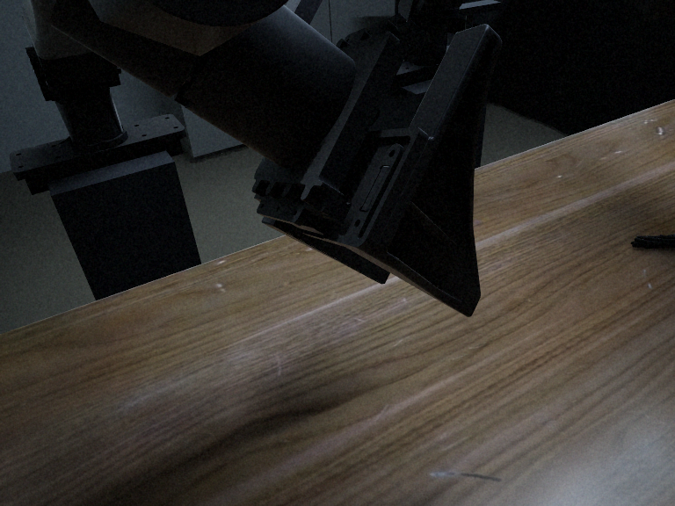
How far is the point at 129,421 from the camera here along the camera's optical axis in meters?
0.336

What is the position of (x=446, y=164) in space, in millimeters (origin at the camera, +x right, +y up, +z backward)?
(46, 37, -226)

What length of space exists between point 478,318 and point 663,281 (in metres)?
0.150

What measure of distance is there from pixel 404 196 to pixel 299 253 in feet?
0.921

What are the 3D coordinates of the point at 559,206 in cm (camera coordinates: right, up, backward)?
(21.0, 4.5, -50.7)

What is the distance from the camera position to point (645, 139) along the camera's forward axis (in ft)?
2.002

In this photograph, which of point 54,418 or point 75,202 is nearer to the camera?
point 54,418

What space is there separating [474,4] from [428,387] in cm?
198.0

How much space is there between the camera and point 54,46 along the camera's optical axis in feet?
1.711

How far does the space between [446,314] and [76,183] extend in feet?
1.496

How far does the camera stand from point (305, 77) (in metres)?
0.207

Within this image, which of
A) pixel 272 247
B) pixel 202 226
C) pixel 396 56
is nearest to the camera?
pixel 396 56

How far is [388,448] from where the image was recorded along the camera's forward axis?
309 mm

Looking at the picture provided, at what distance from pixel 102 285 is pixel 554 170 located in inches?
21.74

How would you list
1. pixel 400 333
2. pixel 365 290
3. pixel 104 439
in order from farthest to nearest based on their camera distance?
pixel 365 290 → pixel 400 333 → pixel 104 439

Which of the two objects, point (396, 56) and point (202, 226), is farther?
point (202, 226)

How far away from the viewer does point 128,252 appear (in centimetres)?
67.3

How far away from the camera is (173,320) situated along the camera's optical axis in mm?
410

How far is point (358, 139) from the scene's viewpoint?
0.697 ft

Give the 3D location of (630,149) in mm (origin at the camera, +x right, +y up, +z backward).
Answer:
(324, 114, -591)

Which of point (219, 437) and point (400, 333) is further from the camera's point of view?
point (400, 333)

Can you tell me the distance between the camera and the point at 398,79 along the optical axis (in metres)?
0.795

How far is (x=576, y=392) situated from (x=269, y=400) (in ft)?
0.630
